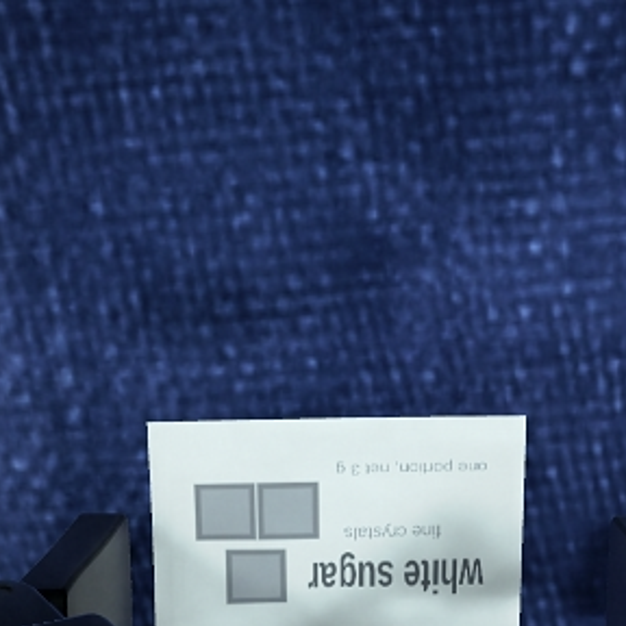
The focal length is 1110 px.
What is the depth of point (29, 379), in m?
0.169
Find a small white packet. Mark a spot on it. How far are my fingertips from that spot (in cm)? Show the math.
Where the fingertips would meet: at (368, 564), depth ~ 17.7 cm
Small white packet: at (246, 574), depth ~ 17.2 cm
Forward = object depth - fingertip depth = 17.2 - 17.7 = -0.5 cm
Right of the fingertips ~ -1.9 cm
Down from the fingertips ~ 0.1 cm
Distance = sqrt(forward**2 + right**2 + down**2) = sqrt((-0.5)**2 + (-1.9)**2 + 0.1**2) = 2.0 cm
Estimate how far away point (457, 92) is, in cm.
16.2
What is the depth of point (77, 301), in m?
0.166
